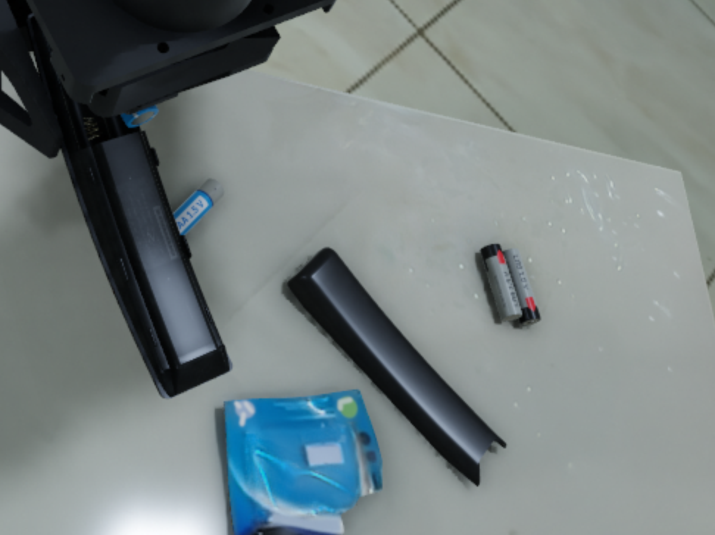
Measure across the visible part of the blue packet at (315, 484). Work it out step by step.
Real size ≈ 8.8 cm
Edges: (228, 492), (382, 479)
Apparent size = √((382 − 228)² + (492 − 479)²) = 155 px
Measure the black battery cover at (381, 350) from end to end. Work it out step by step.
Real size ≈ 15.3 cm
Edges: (304, 263), (479, 459)
Apparent size = √((479 − 304)² + (459 − 263)²) = 263 px
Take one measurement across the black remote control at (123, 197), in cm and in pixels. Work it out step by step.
Real size ≈ 3.4 cm
Edges: (82, 212), (162, 183)
Apparent size = √((162 − 82)² + (212 − 183)²) = 85 px
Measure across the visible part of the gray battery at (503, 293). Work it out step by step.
Real size ≈ 5.0 cm
Edges: (489, 245), (512, 320)
Apparent size = √((512 − 489)² + (320 − 245)²) = 78 px
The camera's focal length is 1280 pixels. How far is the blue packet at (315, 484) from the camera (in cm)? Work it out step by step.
Depth = focal length × real size ÷ apparent size = 1280 × 8.8 ÷ 155 = 72.7 cm
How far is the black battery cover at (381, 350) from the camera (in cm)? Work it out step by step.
Depth = focal length × real size ÷ apparent size = 1280 × 15.3 ÷ 263 = 74.5 cm
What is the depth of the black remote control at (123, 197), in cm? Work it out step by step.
Depth = focal length × real size ÷ apparent size = 1280 × 3.4 ÷ 85 = 51.2 cm
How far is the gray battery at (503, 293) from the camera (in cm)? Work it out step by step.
Depth = focal length × real size ÷ apparent size = 1280 × 5.0 ÷ 78 = 82.1 cm
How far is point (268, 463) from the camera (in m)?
0.689
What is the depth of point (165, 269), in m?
0.511
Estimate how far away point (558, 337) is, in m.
0.839
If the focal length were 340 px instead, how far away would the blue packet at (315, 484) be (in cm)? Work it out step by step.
Depth = focal length × real size ÷ apparent size = 340 × 8.8 ÷ 155 = 19.3 cm
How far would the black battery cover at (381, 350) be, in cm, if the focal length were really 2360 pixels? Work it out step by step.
Depth = focal length × real size ÷ apparent size = 2360 × 15.3 ÷ 263 = 137.3 cm
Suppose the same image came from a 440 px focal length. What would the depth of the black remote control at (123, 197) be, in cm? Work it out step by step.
Depth = focal length × real size ÷ apparent size = 440 × 3.4 ÷ 85 = 17.6 cm
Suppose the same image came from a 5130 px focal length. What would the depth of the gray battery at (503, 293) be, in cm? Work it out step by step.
Depth = focal length × real size ÷ apparent size = 5130 × 5.0 ÷ 78 = 328.8 cm
